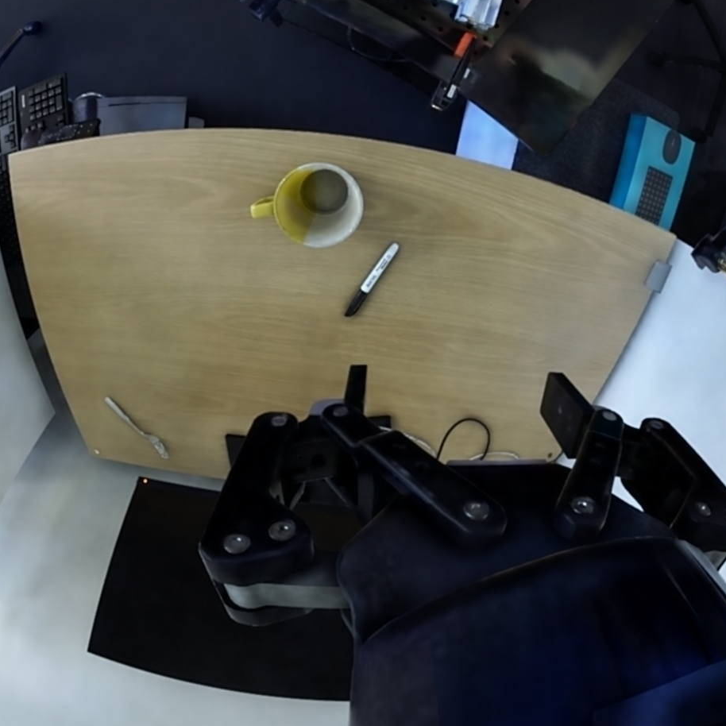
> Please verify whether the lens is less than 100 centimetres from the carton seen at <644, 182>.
yes
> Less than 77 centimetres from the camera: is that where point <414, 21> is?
yes
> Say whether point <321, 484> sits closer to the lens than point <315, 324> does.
no
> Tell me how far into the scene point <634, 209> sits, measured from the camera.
62.0 centimetres
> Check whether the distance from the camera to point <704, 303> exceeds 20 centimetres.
yes
